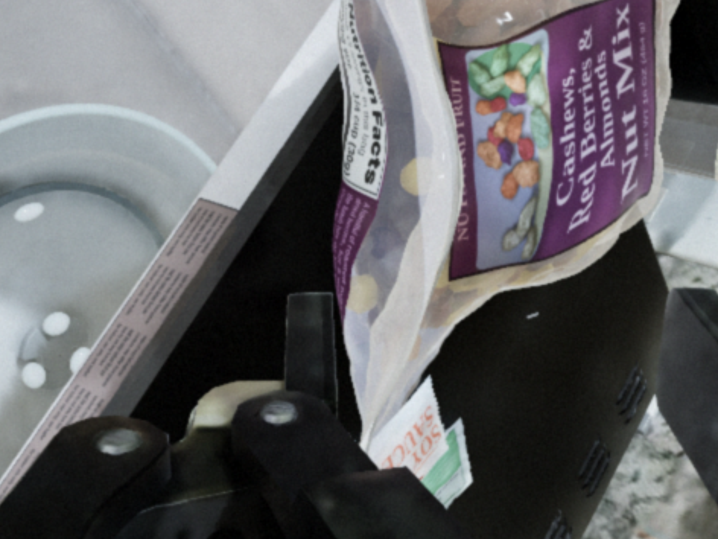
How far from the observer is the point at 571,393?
17.90 inches

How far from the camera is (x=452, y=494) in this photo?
39.1 cm

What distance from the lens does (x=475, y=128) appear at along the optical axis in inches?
10.46

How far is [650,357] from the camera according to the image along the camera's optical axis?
20.31 inches

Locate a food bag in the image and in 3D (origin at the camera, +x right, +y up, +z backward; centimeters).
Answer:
[545, 145], at (5.0, 3.3, -27.8)

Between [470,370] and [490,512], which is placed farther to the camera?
[490,512]

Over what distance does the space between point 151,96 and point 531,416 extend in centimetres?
25.3

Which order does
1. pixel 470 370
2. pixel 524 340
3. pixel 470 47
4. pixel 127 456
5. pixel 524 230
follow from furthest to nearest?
1. pixel 524 340
2. pixel 470 370
3. pixel 524 230
4. pixel 470 47
5. pixel 127 456

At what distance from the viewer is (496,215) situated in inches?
10.85

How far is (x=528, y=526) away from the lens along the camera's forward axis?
18.01 inches

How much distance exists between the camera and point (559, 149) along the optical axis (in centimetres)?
28.3

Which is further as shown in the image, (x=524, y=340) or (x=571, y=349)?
(x=571, y=349)

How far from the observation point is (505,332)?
0.393 m

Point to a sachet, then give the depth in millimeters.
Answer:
(452,469), 385 millimeters

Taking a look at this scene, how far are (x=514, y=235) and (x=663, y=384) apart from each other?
0.392 feet

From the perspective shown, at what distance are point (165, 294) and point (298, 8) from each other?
0.612 ft

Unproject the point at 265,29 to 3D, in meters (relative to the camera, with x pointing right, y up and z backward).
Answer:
(-0.042, 0.107, -0.456)

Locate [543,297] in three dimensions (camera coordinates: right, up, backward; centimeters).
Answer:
(7.3, -1.1, -41.0)

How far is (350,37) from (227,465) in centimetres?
14.6
